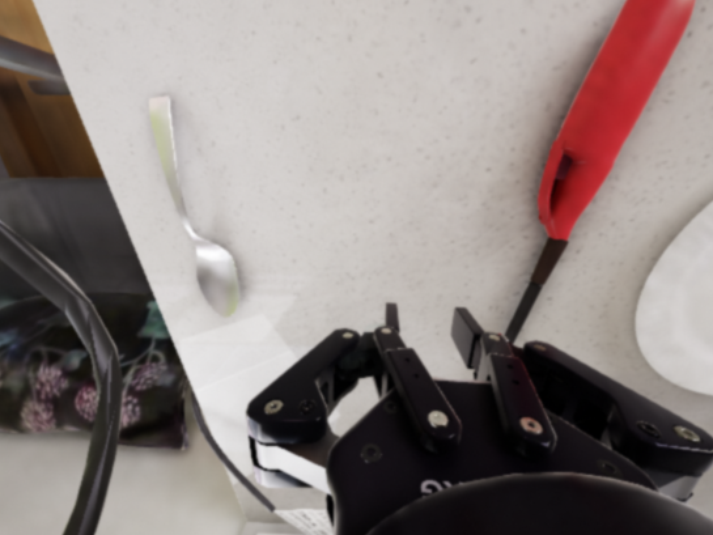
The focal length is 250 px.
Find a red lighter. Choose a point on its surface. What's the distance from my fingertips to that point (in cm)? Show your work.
Where the fingertips would meet: at (425, 319), depth ≈ 17.0 cm
Red lighter: at (646, 33), depth ≈ 13.7 cm
Ahead = object depth − fingertip depth = 13.7 − 17.0 = -3.3 cm
Right of the fingertips ≈ 11.5 cm
Down from the fingertips ≈ -15.8 cm
Total distance = √(ahead² + right² + down²) = √((-3.3)² + 11.5² + (-15.8)²) = 19.8 cm
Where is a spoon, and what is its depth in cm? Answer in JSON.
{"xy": [209, 259], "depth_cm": 23.0}
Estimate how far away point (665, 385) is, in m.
0.261
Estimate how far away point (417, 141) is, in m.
0.186
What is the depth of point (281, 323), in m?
0.256
